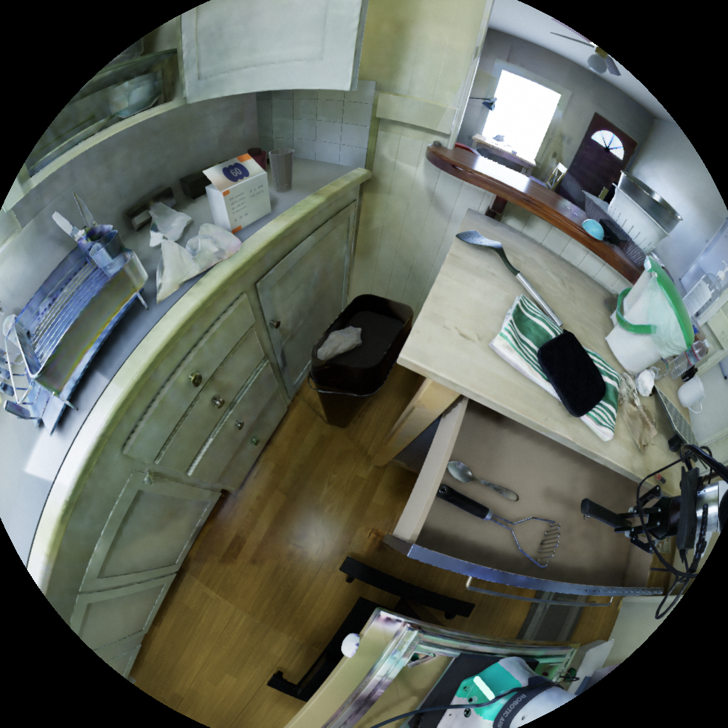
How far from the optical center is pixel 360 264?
1.218 m

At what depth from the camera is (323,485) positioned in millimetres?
1128

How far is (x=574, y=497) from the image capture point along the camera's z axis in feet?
1.584

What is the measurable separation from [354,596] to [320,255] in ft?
4.555

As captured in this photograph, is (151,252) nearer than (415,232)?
Yes

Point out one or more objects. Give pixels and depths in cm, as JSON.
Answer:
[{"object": "cupboard door", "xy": [293, 323], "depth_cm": 94.8}, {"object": "dish rack", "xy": [77, 325], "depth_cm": 26.7}, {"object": "kitchen drawer", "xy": [246, 406], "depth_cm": 83.8}]

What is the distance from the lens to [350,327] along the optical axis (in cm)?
89.3

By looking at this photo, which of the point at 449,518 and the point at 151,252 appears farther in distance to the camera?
the point at 151,252

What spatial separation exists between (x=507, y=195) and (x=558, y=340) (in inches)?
15.95

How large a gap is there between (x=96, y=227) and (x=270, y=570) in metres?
1.325

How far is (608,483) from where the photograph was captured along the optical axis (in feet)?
1.645

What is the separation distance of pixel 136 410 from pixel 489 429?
2.488 ft

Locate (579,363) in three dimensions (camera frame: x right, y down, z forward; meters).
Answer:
(0.416, -0.001, 0.412)

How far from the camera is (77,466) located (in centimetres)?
24.8

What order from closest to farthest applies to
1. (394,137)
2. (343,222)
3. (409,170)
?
1. (394,137)
2. (409,170)
3. (343,222)

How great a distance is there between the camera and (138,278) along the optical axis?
36.5 centimetres

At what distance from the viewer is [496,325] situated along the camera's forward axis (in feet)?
1.548

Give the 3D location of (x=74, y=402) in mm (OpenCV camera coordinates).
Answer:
(-546, 73, 299)
